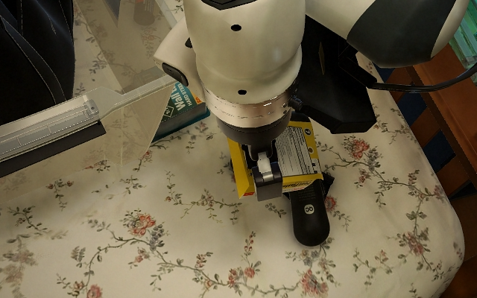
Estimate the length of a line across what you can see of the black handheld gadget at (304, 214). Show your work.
Real size: about 4.9 cm
Endpoints: (292, 217), (326, 210)
Size in the image = sqrt((326 - 292)^2 + (217 - 210)^2) = 35 px
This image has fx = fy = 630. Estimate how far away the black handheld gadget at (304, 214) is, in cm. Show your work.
Distance = focal length * real size / size in the image = 630 * 4.9 / 35 = 88.2 cm
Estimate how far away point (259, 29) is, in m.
0.41
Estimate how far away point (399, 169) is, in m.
0.97
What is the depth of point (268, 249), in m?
0.88
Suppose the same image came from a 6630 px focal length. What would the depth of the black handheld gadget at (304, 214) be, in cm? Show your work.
Distance = focal length * real size / size in the image = 6630 * 4.9 / 35 = 928.2 cm
